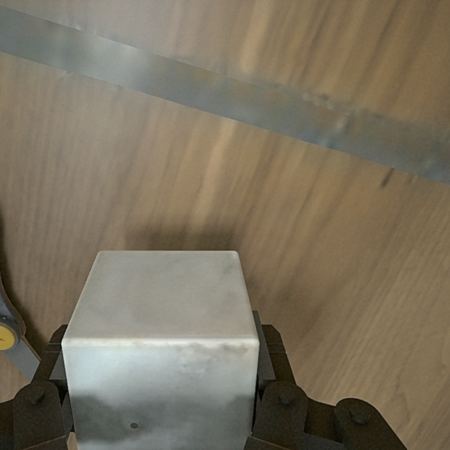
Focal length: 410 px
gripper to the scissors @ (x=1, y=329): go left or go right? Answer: Should be left.
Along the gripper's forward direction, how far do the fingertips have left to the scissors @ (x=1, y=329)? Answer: 4.7 cm more.
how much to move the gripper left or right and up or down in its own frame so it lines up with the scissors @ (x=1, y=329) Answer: The gripper should go 8.8 cm left and 3.5 cm down.
